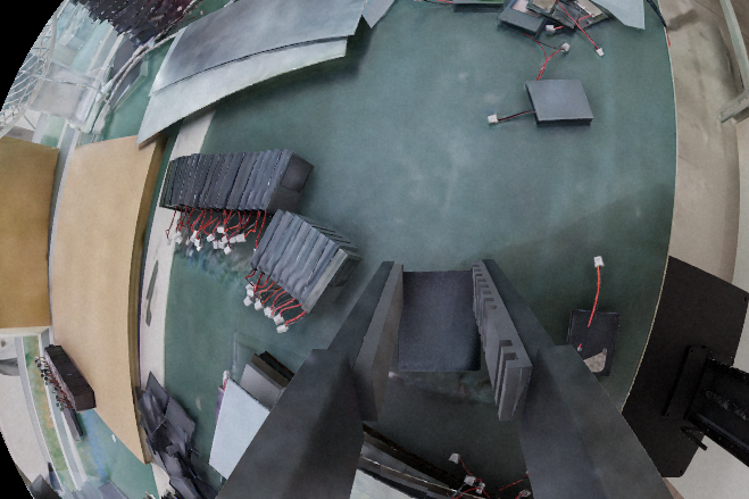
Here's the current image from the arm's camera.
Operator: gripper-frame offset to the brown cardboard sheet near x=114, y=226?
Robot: Left: 27.6 cm, up: 1.4 cm and forward: 7.2 cm.
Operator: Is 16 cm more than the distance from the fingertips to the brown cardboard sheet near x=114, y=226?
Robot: No.
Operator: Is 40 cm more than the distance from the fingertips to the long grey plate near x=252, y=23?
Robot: Yes.
